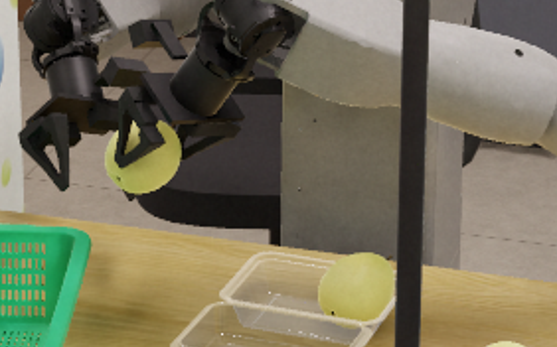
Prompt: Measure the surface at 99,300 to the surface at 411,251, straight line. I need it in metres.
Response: 0.75 metres.

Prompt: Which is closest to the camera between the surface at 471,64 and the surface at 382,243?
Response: The surface at 471,64.

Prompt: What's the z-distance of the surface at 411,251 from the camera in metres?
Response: 2.12 metres.

